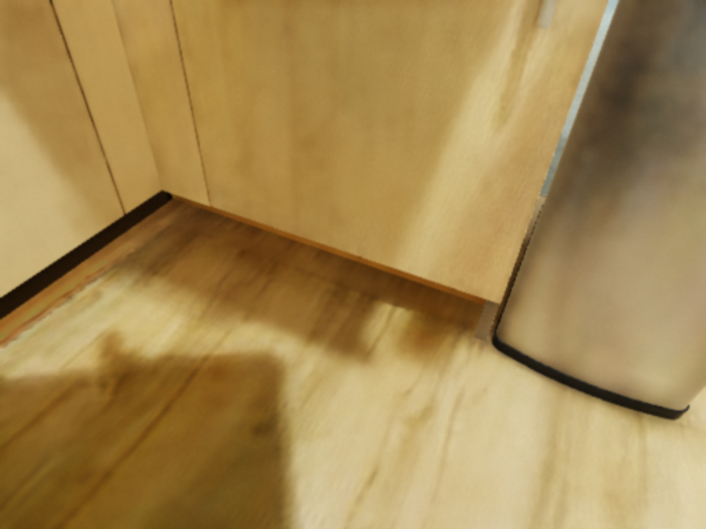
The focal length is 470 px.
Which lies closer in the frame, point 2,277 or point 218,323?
point 2,277

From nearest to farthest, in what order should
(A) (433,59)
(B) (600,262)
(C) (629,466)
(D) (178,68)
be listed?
(A) (433,59) → (B) (600,262) → (C) (629,466) → (D) (178,68)

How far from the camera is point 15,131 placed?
0.537m

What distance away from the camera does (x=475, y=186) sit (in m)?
0.525

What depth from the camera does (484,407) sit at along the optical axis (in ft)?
1.993

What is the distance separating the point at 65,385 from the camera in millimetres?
608

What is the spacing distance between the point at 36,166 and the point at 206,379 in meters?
0.338

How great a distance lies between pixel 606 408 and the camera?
61.3cm

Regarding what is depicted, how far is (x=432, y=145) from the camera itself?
1.699ft

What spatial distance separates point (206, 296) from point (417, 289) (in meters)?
0.338

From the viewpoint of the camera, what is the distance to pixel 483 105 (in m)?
0.468

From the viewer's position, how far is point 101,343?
0.660 metres

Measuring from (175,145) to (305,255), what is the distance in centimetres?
27.2

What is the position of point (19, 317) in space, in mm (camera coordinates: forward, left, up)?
(690, 492, -78)

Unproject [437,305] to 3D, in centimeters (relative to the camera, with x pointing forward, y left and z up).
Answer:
(74.2, -13.5, -6.5)

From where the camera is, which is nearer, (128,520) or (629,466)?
(128,520)

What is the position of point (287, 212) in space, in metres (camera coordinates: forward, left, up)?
(0.681, 0.095, 0.075)

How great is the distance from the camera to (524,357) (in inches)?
25.63

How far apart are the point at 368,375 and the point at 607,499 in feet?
1.012

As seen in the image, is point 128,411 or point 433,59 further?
point 128,411

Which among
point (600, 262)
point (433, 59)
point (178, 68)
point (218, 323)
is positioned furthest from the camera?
point (218, 323)

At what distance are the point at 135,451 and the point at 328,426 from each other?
22.7 centimetres

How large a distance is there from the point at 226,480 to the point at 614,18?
0.596m
